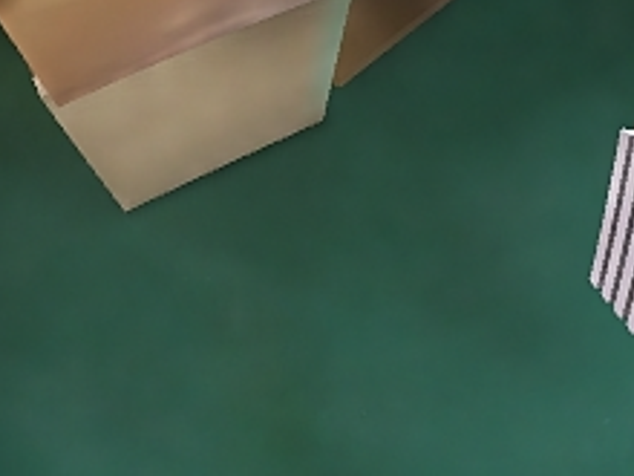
At what distance from the camera does the spot at pixel (563, 41) appear? (Unit: centimeters) Round it.
Answer: 113
At what distance from the camera does the spot at pixel (430, 102) appear? (Unit: centimeters) Round it.
Answer: 109
At what distance from the camera does the spot at pixel (517, 47) appear? (Unit: centimeters) Round it.
Answer: 112
